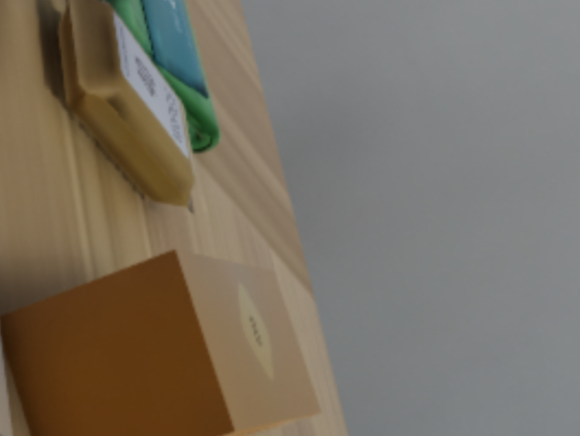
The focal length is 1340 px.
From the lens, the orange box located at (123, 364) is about 50 centimeters away.
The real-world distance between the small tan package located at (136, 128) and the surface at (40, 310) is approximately 21 centimeters.
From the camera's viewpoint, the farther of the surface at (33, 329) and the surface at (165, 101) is the surface at (165, 101).
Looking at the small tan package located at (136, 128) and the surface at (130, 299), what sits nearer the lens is the surface at (130, 299).
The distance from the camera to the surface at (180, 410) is 50 centimeters.
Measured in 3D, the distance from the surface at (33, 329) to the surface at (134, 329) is 4 centimeters.
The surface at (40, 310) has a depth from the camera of 51 centimeters.
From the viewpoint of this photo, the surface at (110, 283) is 51 centimeters away.
